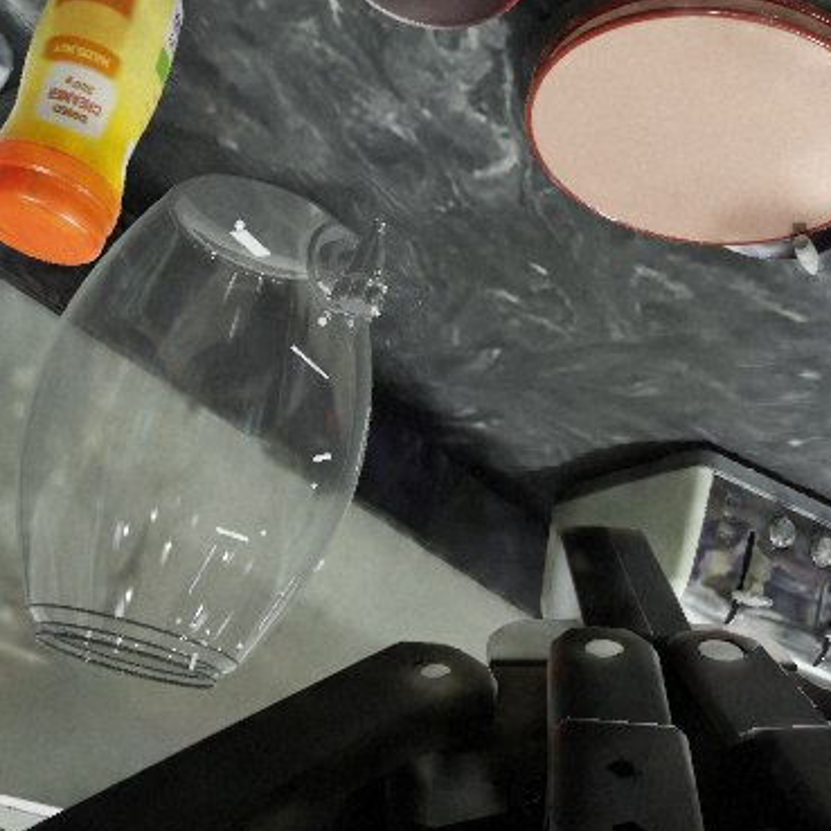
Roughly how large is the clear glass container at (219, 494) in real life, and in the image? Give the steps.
True size ≈ 38.0 cm
Edge pixels: (125, 672), (266, 180)
Apparent size = √((266 - 125)² + (672 - 180)²) = 512 px
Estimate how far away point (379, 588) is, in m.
1.256
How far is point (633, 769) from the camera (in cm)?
9.8
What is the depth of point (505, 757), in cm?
12.0
